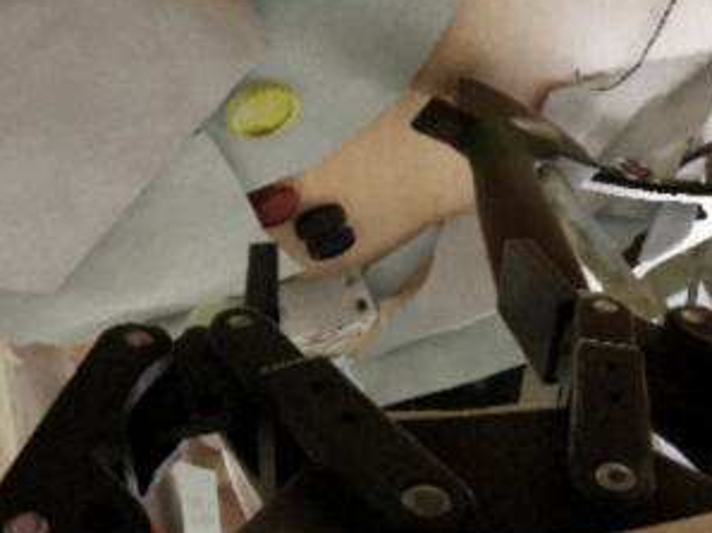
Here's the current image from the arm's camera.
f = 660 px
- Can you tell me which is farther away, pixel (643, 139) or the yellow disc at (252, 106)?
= pixel (643, 139)
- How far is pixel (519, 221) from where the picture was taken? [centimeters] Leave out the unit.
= 23.1
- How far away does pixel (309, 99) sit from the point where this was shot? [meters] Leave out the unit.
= 0.280
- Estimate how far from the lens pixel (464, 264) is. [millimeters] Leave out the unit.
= 460
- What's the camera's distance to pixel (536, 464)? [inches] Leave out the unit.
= 3.6
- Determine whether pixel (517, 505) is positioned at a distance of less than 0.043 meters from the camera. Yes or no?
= no
